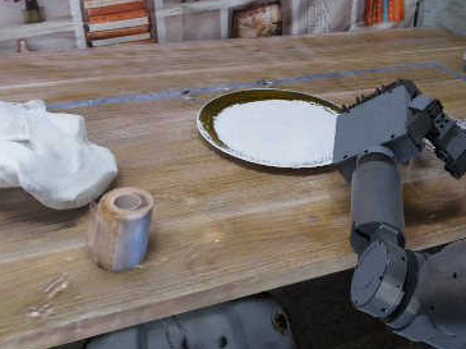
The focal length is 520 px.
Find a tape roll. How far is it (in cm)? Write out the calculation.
Pixel: (114, 211)
Edge pixels: (112, 270), (124, 188)
Size in pixels = sqrt((124 - 112)^2 + (270 - 188)^2) = 83 px
Physical size ≈ 8.5 cm
Depth = focal length * physical size / size in pixels = 520 * 8.5 / 83 = 53.3 cm
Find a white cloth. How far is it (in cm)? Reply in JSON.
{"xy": [19, 156], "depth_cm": 53.7}
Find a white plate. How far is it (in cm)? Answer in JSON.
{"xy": [309, 118], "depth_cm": 87.2}
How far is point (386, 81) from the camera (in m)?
1.055
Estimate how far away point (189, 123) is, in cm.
83.3
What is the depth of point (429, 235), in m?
0.626
